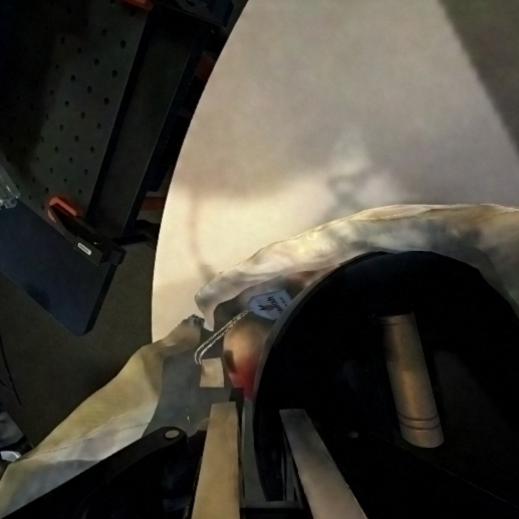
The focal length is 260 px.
| lateral correction for the small torch at x=430, y=433 | 0.113 meters right. |
| sideways offset of the surface at x=92, y=136 from fingertips | 0.169 meters left. |
| the surface at x=105, y=181 approach-axis distance ahead of gripper | 0.147 meters. |
| the surface at x=138, y=17 alignment move from the gripper axis | 0.101 meters left and 0.304 meters up. |
| the surface at x=105, y=181 left-right relation to gripper | Left. |
| the small torch at x=430, y=433 vertical offset from gripper line, gripper frame | 0.028 meters down. |
